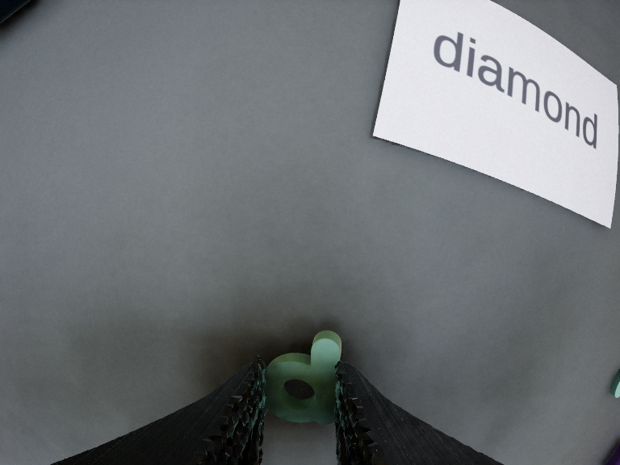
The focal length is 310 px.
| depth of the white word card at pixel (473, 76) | 9.5cm |
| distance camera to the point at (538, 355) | 11.2cm |
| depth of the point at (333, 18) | 9.3cm |
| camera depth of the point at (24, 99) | 9.1cm |
